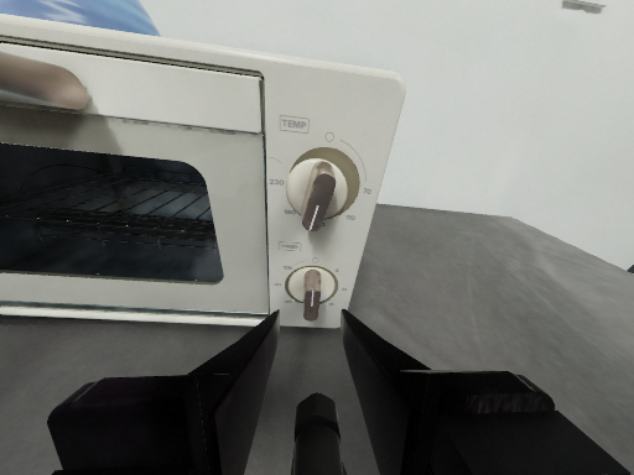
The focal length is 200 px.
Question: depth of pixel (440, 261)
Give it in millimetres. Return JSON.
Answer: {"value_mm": 340}

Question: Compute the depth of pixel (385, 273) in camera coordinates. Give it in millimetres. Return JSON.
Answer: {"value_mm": 293}

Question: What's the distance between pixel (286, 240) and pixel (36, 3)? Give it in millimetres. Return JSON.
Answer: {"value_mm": 176}

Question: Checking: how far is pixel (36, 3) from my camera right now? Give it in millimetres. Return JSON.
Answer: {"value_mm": 101}

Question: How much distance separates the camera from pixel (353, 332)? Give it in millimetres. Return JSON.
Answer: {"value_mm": 94}

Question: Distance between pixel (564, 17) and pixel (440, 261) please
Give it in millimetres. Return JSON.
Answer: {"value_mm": 559}

